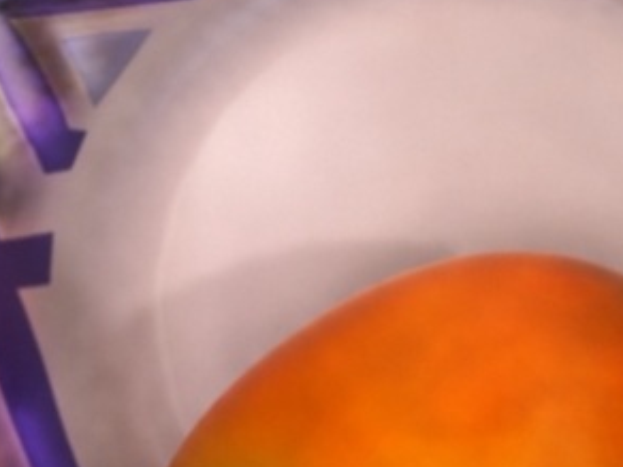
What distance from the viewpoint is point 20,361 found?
18.0cm

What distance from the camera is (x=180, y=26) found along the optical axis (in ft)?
0.58

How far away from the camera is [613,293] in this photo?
143 mm

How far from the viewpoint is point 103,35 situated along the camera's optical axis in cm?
17.1

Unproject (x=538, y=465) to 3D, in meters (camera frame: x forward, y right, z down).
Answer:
(0.128, 0.020, 0.020)

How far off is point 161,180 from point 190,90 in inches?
0.48

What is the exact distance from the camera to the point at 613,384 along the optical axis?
0.13 metres

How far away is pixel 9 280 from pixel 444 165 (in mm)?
54

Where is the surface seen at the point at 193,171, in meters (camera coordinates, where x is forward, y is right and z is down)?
(0.189, -0.015, -0.008)

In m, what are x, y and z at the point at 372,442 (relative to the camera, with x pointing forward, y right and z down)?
(0.130, 0.005, 0.018)

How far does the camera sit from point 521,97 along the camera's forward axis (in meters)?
0.18

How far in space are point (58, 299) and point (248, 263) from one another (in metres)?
0.02

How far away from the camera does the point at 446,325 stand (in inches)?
5.39

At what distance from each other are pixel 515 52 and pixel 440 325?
0.06 meters

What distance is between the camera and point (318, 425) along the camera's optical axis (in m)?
0.13

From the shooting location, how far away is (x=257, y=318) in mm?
191
